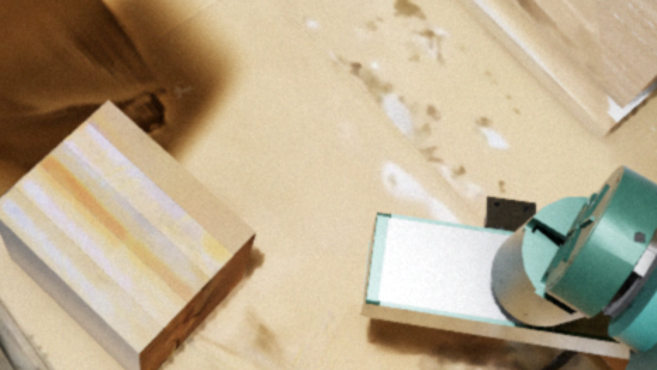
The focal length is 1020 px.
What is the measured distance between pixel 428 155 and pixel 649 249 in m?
0.449

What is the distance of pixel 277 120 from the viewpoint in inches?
28.77

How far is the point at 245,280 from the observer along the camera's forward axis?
0.686 meters

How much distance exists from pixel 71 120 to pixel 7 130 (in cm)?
4.4

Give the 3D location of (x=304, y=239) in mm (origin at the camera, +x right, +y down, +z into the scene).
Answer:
(-17, 37, 703)

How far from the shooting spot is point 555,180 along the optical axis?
78.8 centimetres

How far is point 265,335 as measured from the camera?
676 mm

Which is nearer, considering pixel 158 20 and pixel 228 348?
pixel 228 348

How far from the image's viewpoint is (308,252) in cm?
70.0

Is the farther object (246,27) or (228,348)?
(246,27)

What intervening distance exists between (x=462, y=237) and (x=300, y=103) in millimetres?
273

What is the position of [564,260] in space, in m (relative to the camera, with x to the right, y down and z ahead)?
(0.078, 0.025, 0.348)

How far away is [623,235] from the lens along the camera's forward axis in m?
0.333

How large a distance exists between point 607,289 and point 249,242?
11.50 inches

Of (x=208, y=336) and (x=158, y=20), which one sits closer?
(x=208, y=336)

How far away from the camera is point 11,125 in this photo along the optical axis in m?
0.697

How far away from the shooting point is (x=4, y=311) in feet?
2.256
